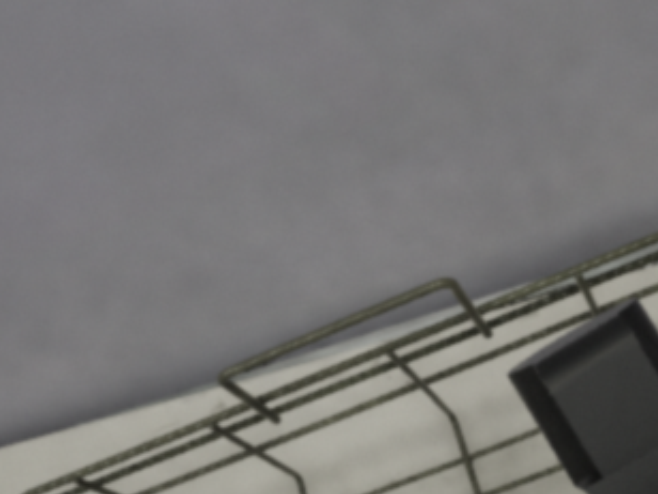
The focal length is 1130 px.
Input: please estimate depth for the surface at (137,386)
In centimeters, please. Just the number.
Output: 85.3
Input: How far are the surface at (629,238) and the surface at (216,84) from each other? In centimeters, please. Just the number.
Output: 34.9
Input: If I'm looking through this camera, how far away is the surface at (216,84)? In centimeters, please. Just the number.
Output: 55.0
